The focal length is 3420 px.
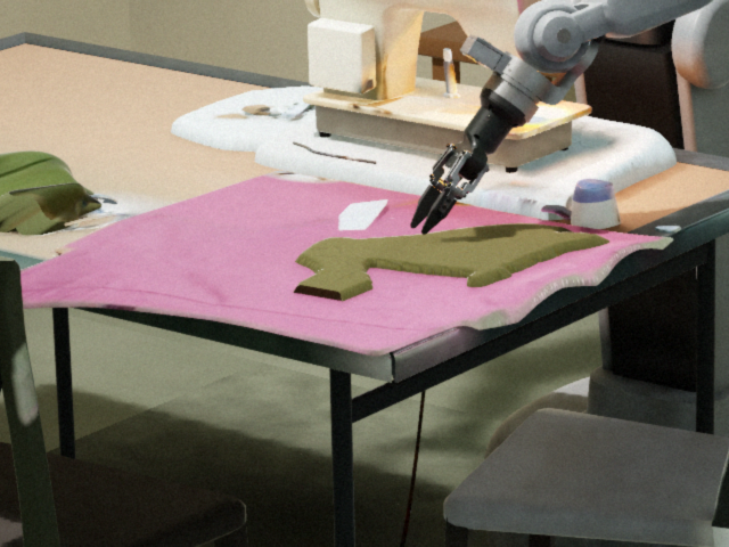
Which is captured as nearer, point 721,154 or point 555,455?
point 555,455

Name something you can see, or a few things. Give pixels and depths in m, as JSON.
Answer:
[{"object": "curled green offcut", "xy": [38, 214], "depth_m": 4.501}, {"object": "green fabric garment", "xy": [459, 254], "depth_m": 4.307}]

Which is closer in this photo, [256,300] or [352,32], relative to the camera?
[256,300]

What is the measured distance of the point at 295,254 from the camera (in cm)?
436.4

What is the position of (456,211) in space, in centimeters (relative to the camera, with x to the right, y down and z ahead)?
(12.1, -8.2, 453.1)

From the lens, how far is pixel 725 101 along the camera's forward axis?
16.343ft

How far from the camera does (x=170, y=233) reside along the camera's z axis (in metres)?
4.467

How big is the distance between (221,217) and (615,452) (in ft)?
2.040

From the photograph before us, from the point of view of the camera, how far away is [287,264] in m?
4.324

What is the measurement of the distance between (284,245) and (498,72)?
13.93 inches

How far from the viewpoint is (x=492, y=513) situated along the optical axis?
14.574 feet

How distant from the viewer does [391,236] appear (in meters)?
4.388

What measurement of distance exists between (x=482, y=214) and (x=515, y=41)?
0.257 meters

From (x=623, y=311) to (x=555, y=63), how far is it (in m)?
0.850

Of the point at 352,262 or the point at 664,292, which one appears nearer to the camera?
the point at 352,262

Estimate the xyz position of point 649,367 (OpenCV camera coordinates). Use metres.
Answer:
(0.429, 0.141, 5.147)

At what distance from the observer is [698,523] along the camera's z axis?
4.377 meters

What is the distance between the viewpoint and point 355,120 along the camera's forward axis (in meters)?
4.755
